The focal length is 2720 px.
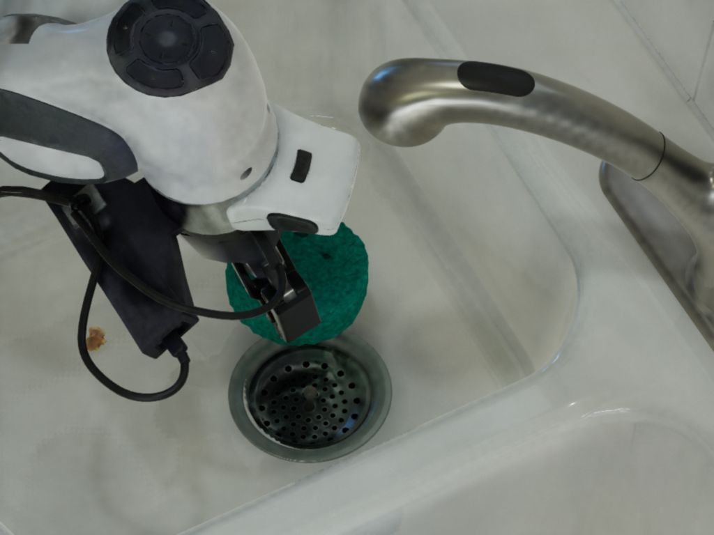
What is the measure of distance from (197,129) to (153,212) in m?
0.15

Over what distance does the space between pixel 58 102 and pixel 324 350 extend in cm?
41.7

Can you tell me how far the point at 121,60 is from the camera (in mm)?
1539

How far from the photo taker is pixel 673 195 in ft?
5.29

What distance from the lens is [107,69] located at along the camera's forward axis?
1542mm

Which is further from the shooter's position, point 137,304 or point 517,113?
point 137,304

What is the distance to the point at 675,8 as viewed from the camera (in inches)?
69.88

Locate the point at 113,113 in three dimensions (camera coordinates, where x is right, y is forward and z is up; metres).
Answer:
(-0.140, 1.566, 0.089)

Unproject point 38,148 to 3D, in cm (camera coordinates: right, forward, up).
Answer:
(-18.8, 159.8, 7.0)

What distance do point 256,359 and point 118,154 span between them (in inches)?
14.20

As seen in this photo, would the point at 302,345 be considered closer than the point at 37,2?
No

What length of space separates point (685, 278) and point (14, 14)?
455mm

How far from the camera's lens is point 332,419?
192.3 centimetres

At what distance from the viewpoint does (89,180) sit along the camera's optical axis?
63.85 inches

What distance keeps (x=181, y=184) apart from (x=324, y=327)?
25.5 cm

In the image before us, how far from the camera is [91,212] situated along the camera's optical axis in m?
1.69

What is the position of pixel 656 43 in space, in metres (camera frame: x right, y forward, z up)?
(0.201, 1.822, 0.150)

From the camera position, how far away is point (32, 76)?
5.176ft

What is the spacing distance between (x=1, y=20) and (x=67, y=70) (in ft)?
0.22

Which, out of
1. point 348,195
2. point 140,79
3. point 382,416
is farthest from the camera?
point 382,416

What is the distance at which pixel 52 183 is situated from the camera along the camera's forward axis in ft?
5.64

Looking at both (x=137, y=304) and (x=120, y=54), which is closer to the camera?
(x=120, y=54)

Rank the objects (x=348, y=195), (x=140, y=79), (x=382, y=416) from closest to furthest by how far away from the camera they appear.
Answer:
(x=140, y=79) → (x=348, y=195) → (x=382, y=416)
